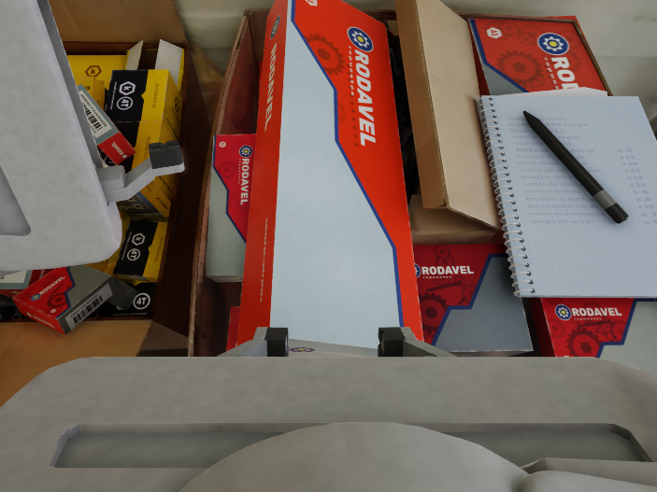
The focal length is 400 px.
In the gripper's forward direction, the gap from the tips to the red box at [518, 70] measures 10.6 inches.
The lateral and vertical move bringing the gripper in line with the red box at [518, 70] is 8.2 inches right and 7.2 inches up.
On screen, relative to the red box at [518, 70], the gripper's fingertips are lower.
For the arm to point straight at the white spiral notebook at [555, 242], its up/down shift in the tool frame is 0.7 inches up.
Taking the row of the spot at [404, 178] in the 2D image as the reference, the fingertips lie below it.
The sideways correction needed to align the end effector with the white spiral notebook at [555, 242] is 7.7 inches right.
